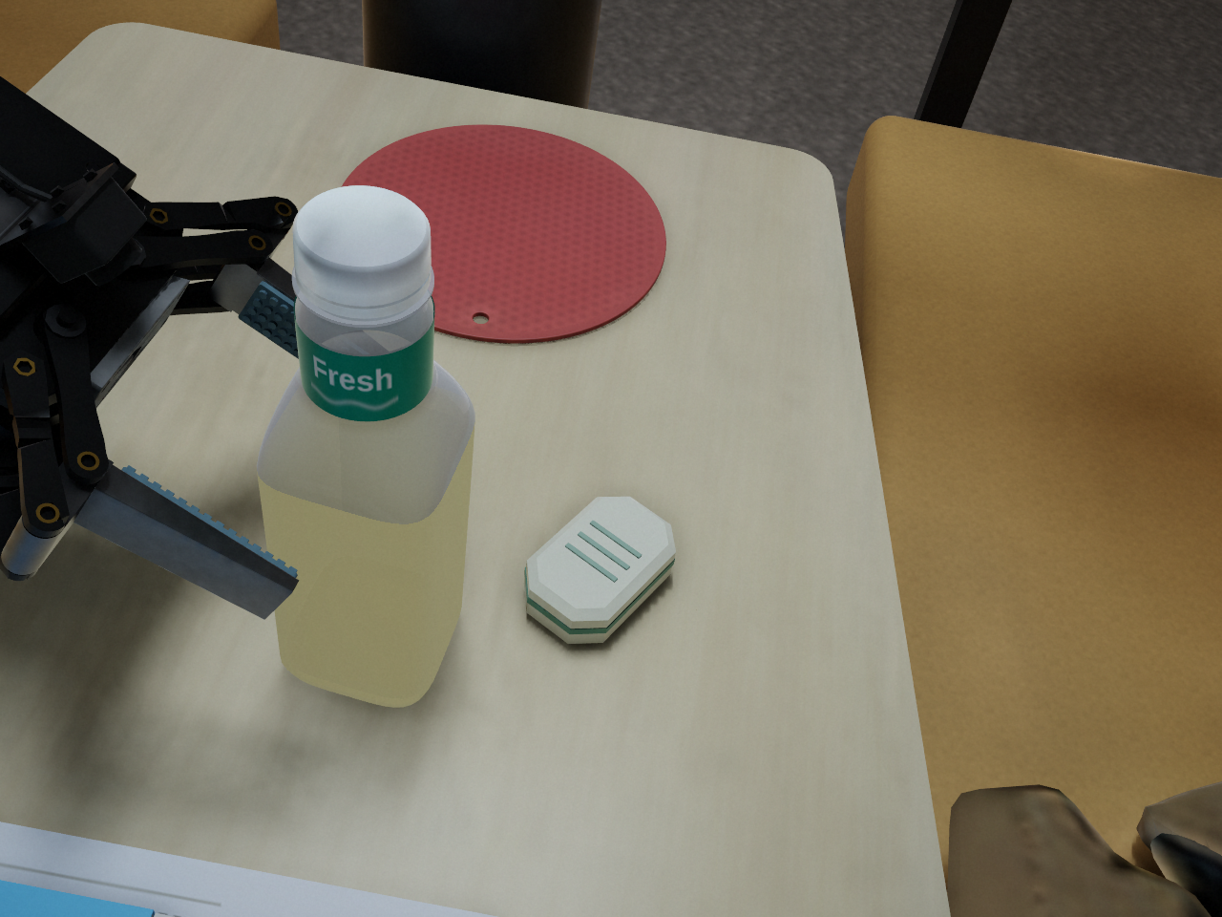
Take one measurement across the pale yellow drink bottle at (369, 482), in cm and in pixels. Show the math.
True size ≈ 7.3 cm
Edges: (257, 475), (470, 490)
Size in pixels = √((470 - 257)² + (490 - 475)²) = 214 px
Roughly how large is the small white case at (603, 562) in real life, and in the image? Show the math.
True size ≈ 6.6 cm
Edges: (542, 624), (653, 513)
Size in pixels = √((653 - 542)² + (624 - 513)²) = 157 px
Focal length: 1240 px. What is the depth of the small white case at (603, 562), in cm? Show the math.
Depth = focal length × true size / size in pixels = 1240 × 6.6 / 157 = 52.1 cm
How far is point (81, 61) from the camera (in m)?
0.709
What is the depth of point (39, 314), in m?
0.366
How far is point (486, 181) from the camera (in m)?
0.679
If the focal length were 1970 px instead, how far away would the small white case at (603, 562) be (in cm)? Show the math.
Depth = focal length × true size / size in pixels = 1970 × 6.6 / 157 = 82.8 cm
